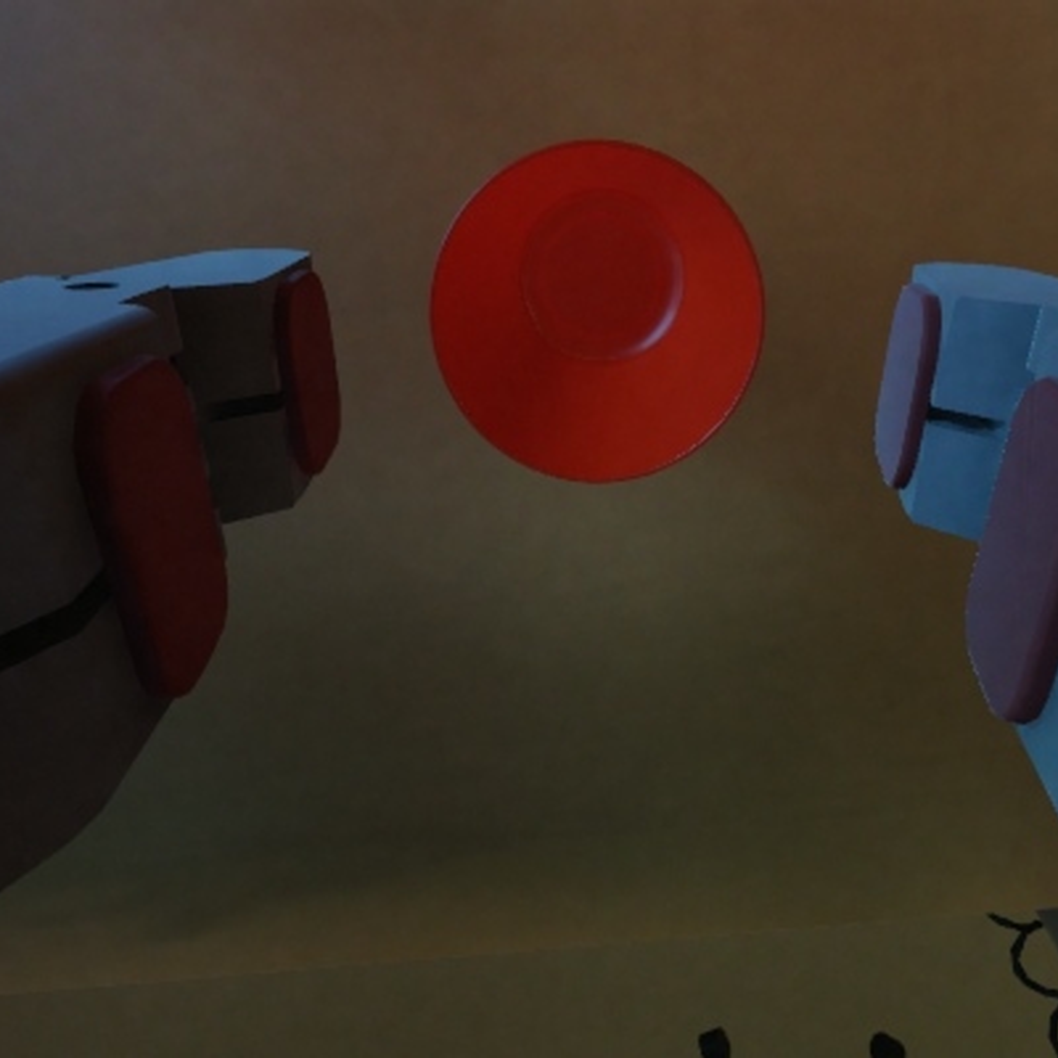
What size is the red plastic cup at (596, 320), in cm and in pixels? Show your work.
Real span ≈ 8.1 cm
Endpoints: (596, 140), (596, 484)
Span in pixels = 484 - 140 = 344 px
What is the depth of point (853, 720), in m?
0.332
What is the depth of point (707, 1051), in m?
1.540
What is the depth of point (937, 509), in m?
0.116
